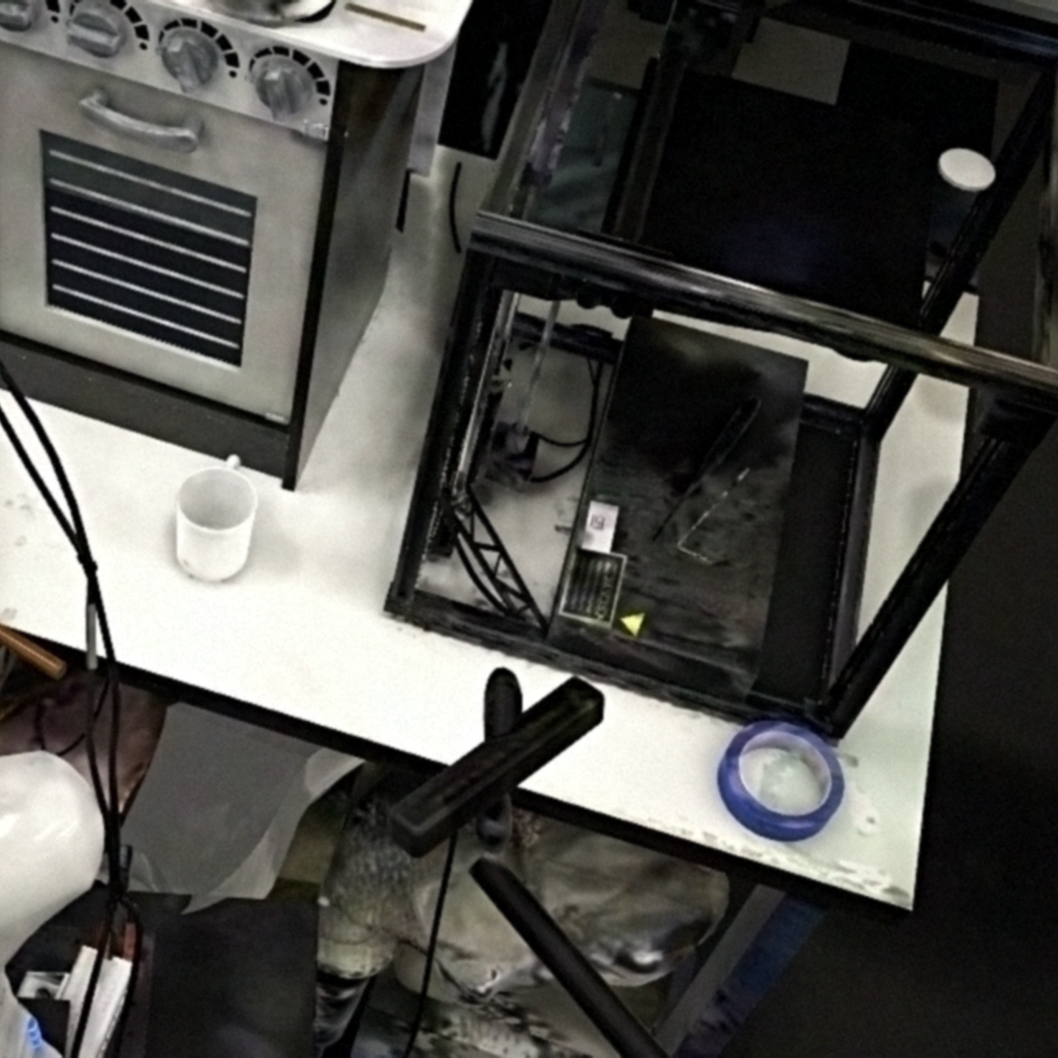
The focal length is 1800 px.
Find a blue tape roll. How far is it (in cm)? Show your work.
Pixel: (759, 819)
Endpoints: (729, 746), (832, 815)
Span in the image = sqrt((832 - 729)**2 + (815 - 746)**2) = 124 px
True span ~ 10.1 cm
Depth = focal length * true span / span in the image = 1800 * 10.1 / 124 = 146.6 cm
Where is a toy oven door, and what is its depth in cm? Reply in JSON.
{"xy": [76, 200], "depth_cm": 150.3}
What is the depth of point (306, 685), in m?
1.556
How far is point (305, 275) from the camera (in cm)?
147.3
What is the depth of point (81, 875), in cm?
110.9
